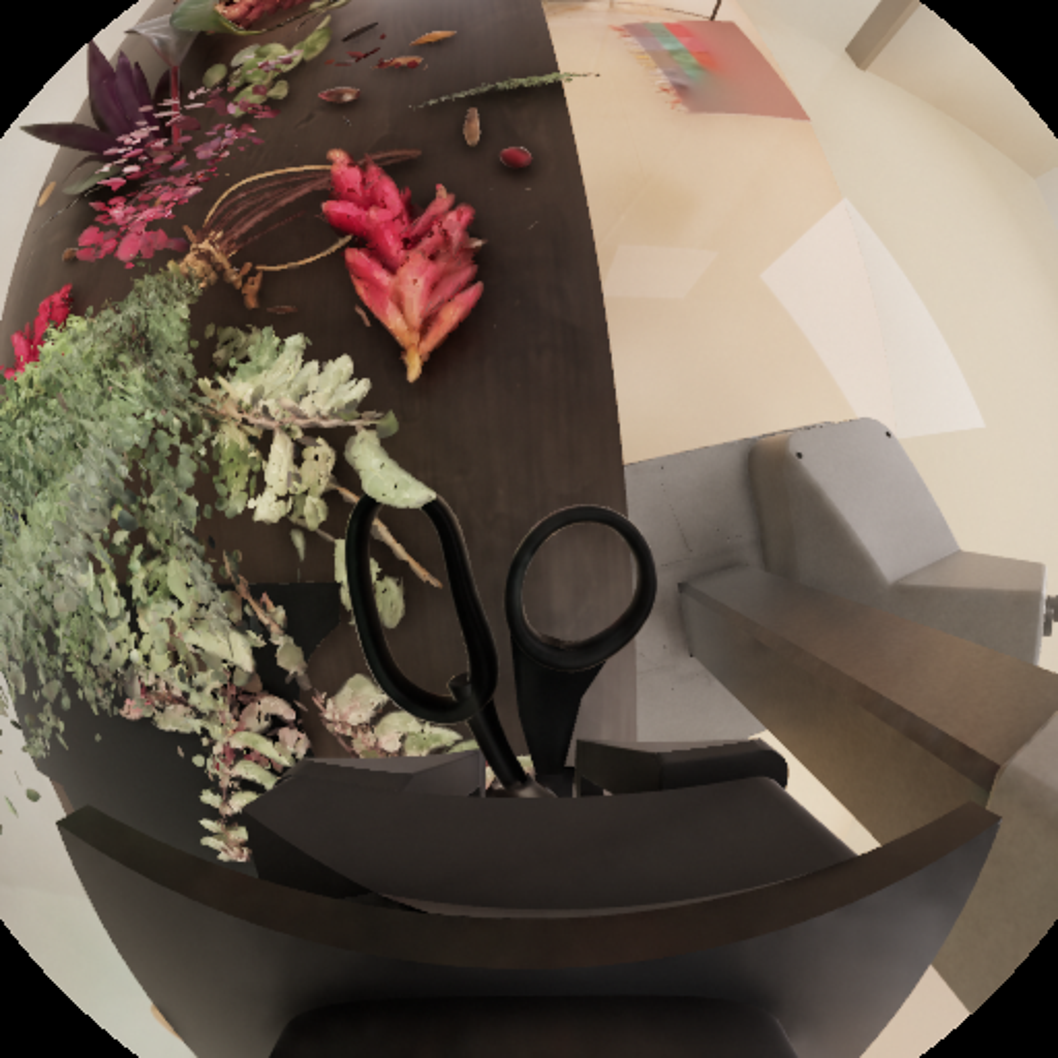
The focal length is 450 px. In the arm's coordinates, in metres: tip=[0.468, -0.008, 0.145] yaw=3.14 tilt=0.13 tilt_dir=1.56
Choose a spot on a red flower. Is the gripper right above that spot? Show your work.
Red flower: pixel (414, 284)
Going straight down, the gripper lands at: (530, 693)
Gap right in the picture ≈ -0.039 m
Gap up in the picture ≈ 0.151 m
Picture right, in the arm's axes = (cos(yaw), sin(yaw)) = (cos(3.14), sin(3.14)) = (-1.000, 0.002)
Picture up, in the arm's axes = (-sin(yaw), cos(yaw)) = (-0.002, -1.000)
Move = gap right × picture right + gap up × picture up = -0.039 × (-1.000, 0.002) + 0.151 × (-0.002, -1.000) = (0.039, -0.151) m
New position = tip + move = (0.468, -0.008) + (0.039, -0.151) = (0.507, -0.159) m
Length of the move = √(0.039² + (-0.151)²) = 0.156 m
Lined up (within 0.02 m)? 0.156 ≥ 0.02, so no
